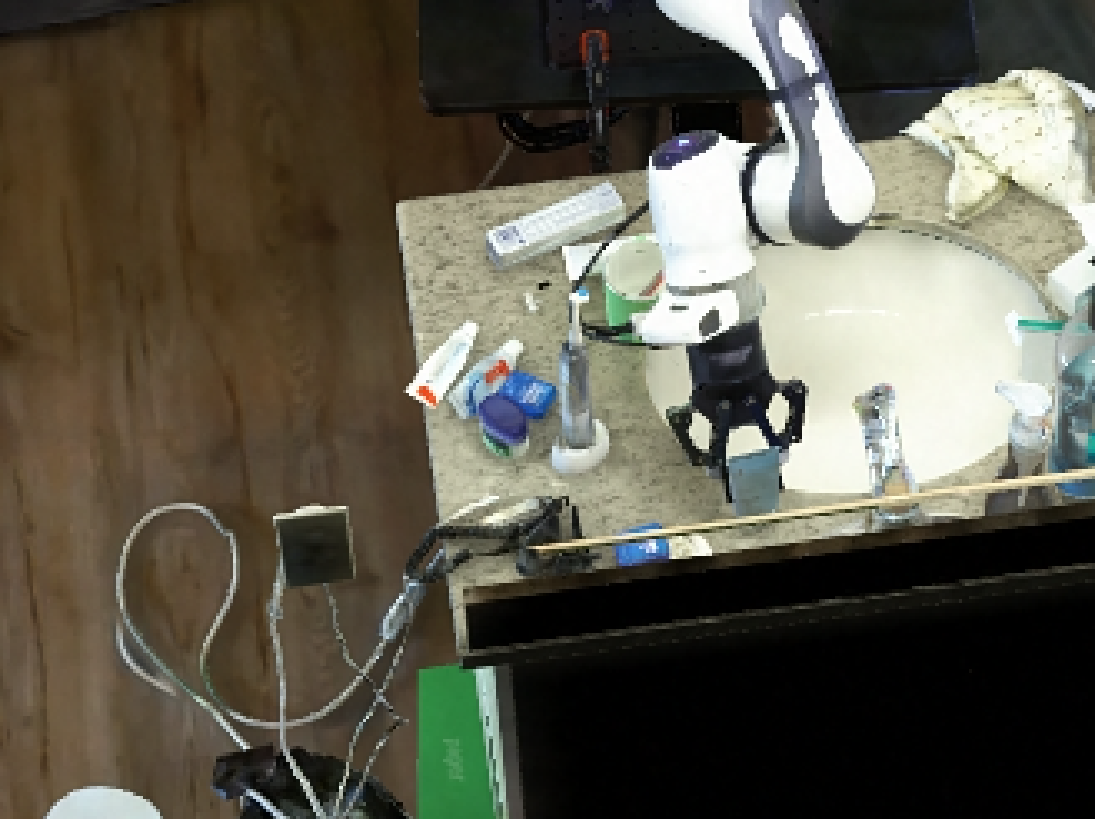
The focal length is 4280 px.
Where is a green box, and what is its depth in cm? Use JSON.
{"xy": [454, 744], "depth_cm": 456.2}
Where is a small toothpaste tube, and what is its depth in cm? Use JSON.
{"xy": [464, 397], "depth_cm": 427.3}
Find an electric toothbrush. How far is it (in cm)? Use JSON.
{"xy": [570, 364], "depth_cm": 411.9}
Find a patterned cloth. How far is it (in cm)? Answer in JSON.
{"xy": [1046, 118], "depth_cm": 444.5}
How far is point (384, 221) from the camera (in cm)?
552.5
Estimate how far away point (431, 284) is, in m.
4.383
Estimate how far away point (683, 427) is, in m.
4.122
